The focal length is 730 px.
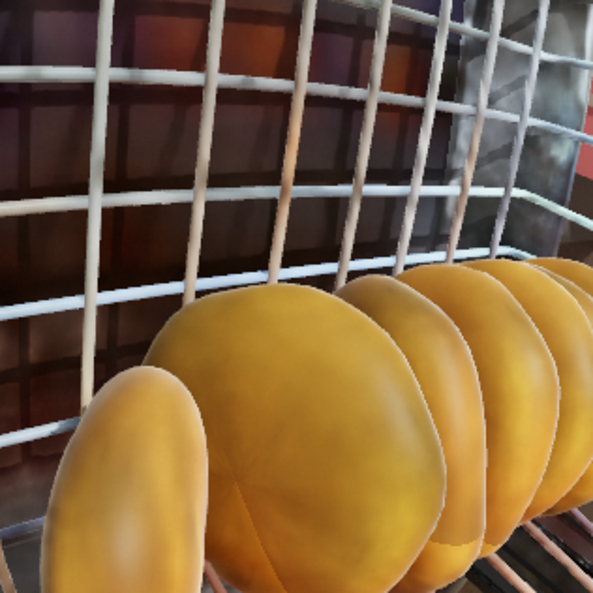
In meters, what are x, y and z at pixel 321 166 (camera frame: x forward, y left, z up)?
(0.248, -0.009, 0.044)

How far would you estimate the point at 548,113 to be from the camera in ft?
0.878

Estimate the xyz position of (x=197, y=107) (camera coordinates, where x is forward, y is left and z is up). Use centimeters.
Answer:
(20.9, 2.7, 5.6)

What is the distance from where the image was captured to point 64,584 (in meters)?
0.109

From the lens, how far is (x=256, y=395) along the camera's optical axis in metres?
0.161

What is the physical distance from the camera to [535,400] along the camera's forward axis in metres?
0.182

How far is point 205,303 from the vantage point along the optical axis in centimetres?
17.8

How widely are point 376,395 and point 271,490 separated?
34 millimetres

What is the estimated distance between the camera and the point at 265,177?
234 mm

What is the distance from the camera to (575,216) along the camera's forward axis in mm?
265

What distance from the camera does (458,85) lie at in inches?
10.90

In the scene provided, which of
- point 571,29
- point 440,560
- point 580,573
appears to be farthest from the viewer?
point 571,29

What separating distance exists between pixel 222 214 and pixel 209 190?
0.160ft

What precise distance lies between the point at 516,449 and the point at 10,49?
164 mm

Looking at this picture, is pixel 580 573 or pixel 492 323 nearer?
pixel 492 323

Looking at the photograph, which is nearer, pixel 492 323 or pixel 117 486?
pixel 117 486

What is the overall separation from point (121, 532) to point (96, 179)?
0.259 feet
